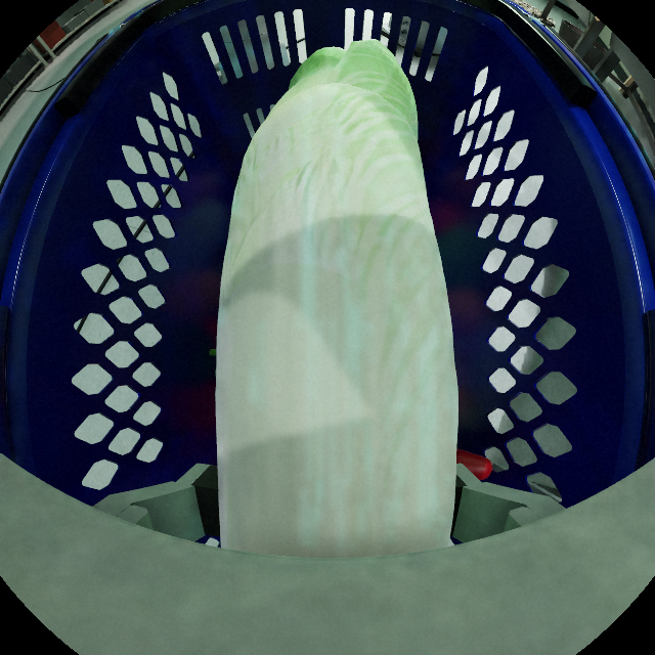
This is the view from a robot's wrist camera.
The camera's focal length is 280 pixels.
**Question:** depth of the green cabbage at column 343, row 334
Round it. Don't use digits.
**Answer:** five centimetres

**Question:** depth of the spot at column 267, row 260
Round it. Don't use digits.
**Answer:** seven centimetres

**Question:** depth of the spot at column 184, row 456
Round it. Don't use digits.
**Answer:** twenty centimetres

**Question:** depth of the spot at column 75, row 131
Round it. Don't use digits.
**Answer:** eight centimetres

